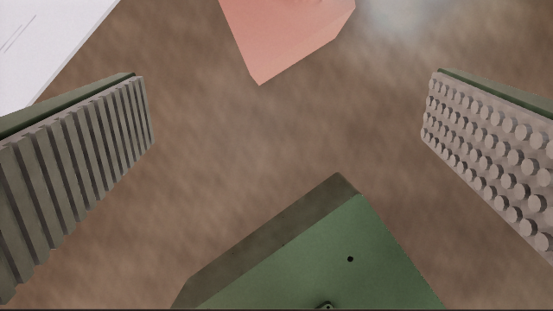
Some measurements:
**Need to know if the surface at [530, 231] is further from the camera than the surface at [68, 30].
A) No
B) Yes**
A

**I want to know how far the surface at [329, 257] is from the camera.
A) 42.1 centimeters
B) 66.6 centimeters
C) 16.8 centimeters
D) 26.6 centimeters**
B

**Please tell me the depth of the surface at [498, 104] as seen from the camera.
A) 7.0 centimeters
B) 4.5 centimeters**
A

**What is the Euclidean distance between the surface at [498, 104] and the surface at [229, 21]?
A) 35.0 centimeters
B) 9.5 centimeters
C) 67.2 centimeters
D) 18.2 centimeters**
C

